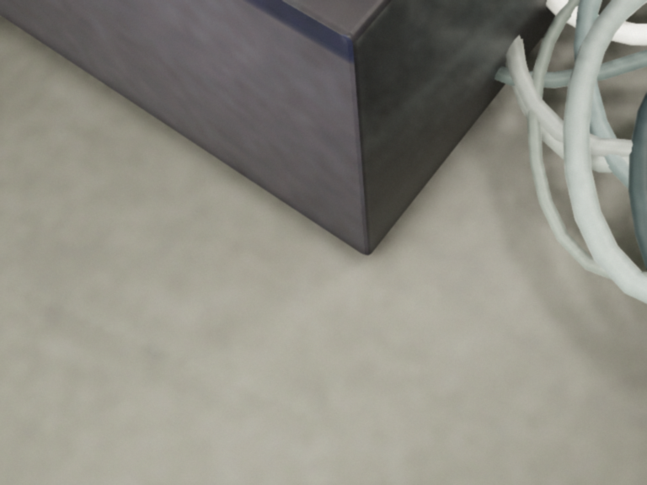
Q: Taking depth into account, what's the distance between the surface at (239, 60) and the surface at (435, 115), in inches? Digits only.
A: 2
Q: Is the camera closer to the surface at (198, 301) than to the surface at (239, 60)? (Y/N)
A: N
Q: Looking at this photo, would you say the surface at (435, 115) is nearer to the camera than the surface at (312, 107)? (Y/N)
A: N
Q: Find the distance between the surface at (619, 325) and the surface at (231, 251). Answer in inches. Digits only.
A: 4
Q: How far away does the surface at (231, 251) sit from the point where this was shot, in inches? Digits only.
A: 10
